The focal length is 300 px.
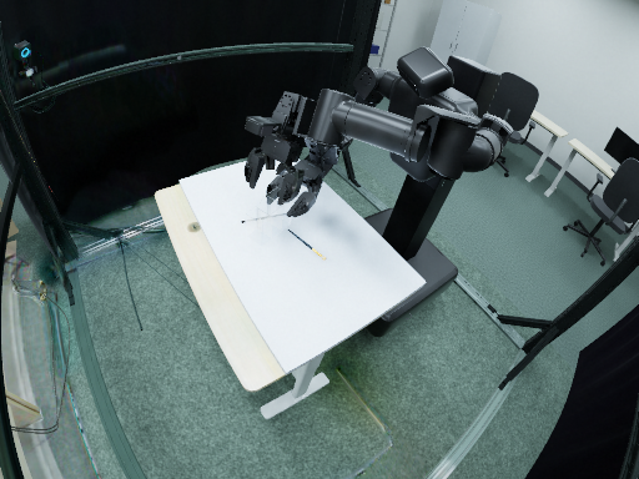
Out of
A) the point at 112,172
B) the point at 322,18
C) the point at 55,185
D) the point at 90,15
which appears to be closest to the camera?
the point at 90,15

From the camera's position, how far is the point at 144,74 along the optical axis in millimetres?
1325

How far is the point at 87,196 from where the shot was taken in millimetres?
1525

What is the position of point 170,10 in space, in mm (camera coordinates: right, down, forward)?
(-822, -1262, 1192)

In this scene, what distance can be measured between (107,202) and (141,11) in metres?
1.214

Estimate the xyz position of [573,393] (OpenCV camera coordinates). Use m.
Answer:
(1.521, 0.923, 1.194)

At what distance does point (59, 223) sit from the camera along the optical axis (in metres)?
1.204

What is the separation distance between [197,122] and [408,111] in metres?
1.563

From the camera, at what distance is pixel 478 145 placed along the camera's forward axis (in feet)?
1.674

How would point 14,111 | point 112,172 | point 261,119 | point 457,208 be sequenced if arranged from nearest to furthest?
point 261,119
point 14,111
point 112,172
point 457,208

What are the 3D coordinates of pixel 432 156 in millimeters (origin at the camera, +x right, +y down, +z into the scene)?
(217, -159, 540)

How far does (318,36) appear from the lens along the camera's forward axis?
1.863 m

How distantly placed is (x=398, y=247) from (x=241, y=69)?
5.089 ft

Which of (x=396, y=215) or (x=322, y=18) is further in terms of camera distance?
(x=322, y=18)

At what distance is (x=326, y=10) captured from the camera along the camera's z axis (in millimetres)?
1734

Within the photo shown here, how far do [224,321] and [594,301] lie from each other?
159.0 cm

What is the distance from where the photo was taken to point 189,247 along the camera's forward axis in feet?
2.826

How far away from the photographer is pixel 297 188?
687 millimetres

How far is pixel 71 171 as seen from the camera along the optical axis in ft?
4.418

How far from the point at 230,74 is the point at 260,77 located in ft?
0.758

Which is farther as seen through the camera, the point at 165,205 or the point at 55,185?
the point at 55,185

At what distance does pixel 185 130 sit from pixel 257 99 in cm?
57.3

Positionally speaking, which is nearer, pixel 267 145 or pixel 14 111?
pixel 267 145
